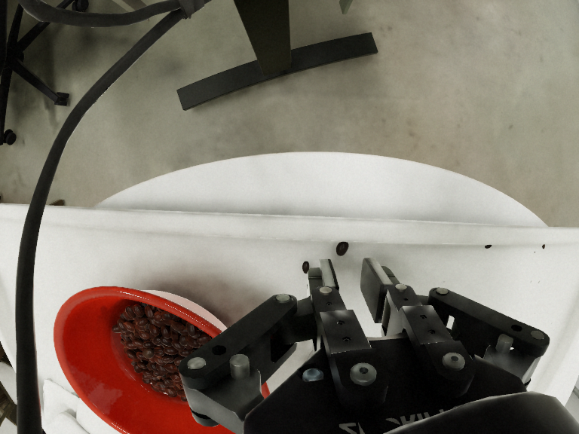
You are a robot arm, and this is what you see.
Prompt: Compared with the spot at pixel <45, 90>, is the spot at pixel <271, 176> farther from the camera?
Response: no

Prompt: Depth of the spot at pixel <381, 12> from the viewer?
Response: about 76.5cm

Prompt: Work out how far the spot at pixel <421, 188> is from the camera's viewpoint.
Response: about 17.9cm

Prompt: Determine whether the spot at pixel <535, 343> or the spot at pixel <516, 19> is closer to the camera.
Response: the spot at pixel <535, 343>

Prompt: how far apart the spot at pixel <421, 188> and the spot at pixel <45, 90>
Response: about 119.5cm

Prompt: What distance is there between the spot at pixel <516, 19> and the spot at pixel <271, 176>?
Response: about 133.6cm

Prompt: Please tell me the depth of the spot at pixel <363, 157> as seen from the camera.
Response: about 17.5cm

